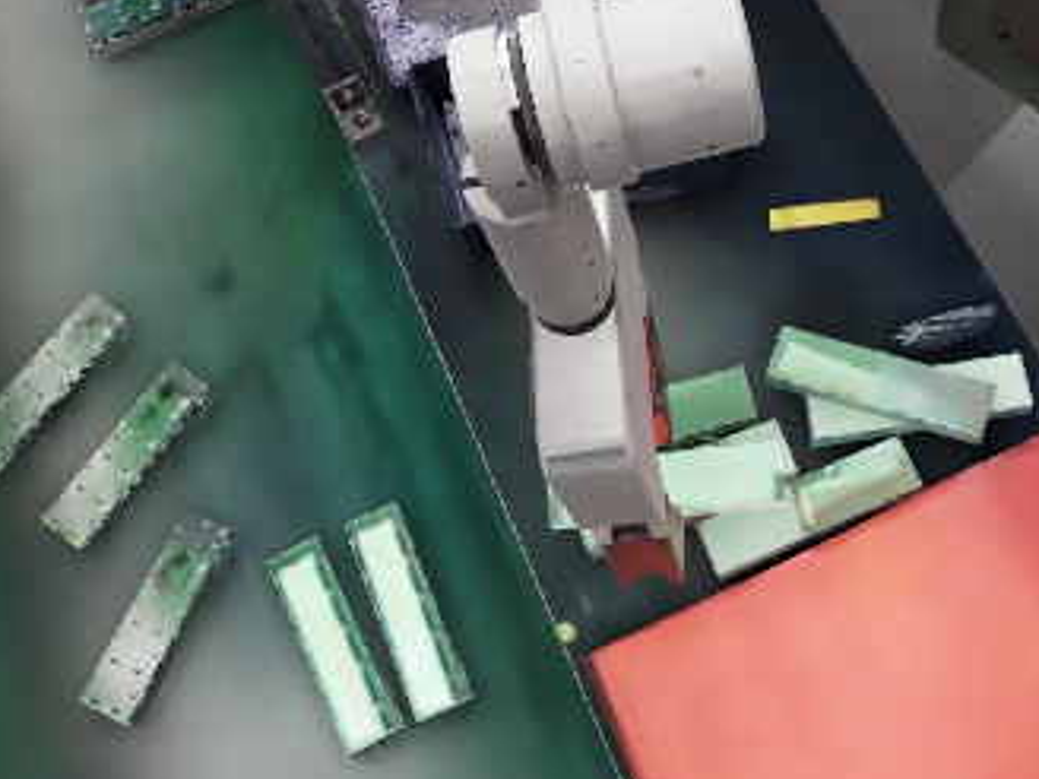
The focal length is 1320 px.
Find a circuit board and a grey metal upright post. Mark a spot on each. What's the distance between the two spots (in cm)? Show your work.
Circuit board: pixel (140, 647), depth ≈ 98.0 cm
Grey metal upright post: pixel (331, 58), depth ≈ 109.3 cm
Offset in the image plane ≈ 48.2 cm
Depth offset = 109.3 - 98.0 = 11.3 cm
Straight-line distance = √(offset in the image plane² + depth offset²) = √(48.2² + 11.3²) = 49.5 cm
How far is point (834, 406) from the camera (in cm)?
98.1
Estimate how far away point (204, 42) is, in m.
1.195
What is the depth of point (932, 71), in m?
1.967
